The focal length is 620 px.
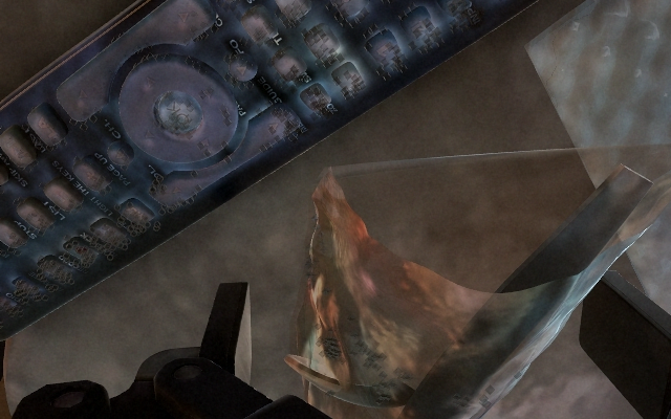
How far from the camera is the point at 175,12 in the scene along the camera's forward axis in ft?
0.402

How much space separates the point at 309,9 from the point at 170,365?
0.072 m

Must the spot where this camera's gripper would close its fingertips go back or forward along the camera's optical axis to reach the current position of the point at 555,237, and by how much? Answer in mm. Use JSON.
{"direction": "back", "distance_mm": 50}

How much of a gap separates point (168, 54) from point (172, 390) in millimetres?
66

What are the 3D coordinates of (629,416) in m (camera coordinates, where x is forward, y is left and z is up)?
(0.242, -0.114, -0.081)

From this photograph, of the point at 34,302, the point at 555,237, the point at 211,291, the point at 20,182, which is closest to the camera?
the point at 555,237

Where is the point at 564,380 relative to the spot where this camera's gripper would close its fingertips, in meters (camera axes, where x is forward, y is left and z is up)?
(0.056, -0.064, -0.040)

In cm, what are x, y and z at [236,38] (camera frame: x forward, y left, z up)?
(12.5, 2.0, 3.5)

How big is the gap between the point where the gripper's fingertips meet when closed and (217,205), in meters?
0.058

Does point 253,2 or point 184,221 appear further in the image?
point 184,221

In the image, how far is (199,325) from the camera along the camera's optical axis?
200mm

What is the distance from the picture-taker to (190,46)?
0.127 meters

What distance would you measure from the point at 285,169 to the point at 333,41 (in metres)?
0.053

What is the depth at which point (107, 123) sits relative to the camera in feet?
0.446

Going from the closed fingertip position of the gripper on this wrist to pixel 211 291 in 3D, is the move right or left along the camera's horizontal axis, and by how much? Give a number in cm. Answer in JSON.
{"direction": "left", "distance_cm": 5.9}

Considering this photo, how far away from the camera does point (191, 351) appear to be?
4.94 inches

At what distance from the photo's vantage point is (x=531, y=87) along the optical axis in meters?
0.162

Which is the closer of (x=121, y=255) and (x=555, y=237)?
(x=555, y=237)

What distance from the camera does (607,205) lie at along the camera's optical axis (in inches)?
4.66

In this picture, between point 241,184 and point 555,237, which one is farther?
point 241,184

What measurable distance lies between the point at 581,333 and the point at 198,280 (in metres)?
0.110

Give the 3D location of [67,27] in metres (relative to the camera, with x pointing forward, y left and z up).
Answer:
(0.146, 0.063, 0.043)

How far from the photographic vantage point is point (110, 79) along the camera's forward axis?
13.0cm

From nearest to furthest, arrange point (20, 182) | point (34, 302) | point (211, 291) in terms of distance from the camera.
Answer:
point (20, 182) < point (34, 302) < point (211, 291)

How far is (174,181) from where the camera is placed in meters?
0.144

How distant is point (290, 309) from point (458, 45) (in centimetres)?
10.4
